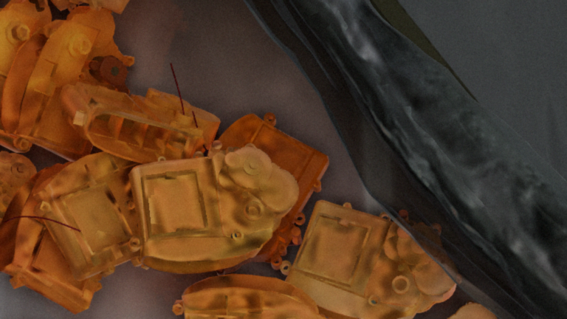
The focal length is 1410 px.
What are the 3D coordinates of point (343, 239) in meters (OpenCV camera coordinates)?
(0.039, 0.051, 0.904)

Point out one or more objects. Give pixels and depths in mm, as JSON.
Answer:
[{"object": "orange gearbox", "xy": [183, 214], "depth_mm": 863}]

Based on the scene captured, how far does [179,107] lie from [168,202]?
8.8 cm

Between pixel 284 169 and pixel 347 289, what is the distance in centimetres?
9.0

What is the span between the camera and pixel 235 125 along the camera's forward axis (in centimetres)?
92.9

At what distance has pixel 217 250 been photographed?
2.806ft

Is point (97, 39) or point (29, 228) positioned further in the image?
point (97, 39)

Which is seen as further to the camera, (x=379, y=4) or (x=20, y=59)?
(x=20, y=59)

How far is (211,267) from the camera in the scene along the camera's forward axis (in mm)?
877

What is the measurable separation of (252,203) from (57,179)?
120 millimetres

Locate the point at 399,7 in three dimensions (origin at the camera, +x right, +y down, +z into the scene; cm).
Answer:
(5.8, -7.7, 70.7)

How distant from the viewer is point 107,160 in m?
0.884

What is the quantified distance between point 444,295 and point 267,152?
15.0 centimetres

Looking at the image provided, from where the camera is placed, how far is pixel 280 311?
86.6 centimetres

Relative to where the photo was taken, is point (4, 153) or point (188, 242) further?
point (4, 153)

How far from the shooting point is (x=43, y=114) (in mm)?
911

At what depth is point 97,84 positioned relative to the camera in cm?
95.1

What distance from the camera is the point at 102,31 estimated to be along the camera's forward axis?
94.6 centimetres
